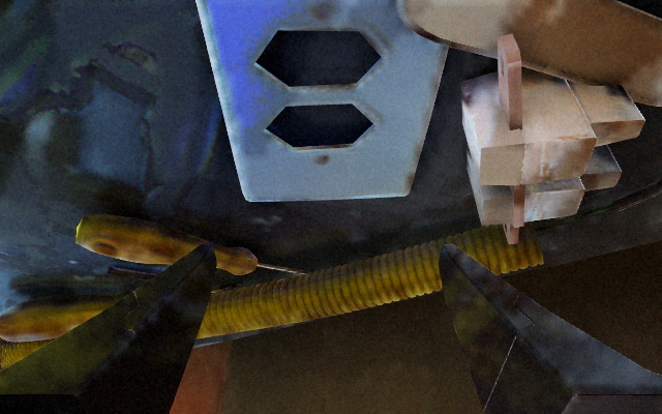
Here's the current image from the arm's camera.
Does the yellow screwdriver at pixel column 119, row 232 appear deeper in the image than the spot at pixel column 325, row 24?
yep
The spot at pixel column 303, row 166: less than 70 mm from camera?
nope
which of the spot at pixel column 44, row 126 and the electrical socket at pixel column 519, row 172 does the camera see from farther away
the spot at pixel column 44, row 126
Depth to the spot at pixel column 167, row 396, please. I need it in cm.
roughly 12.3 cm
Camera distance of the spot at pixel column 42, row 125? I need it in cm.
roughly 16.7 cm
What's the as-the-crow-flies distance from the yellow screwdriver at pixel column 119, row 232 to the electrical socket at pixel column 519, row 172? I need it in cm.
roughly 16.9 cm
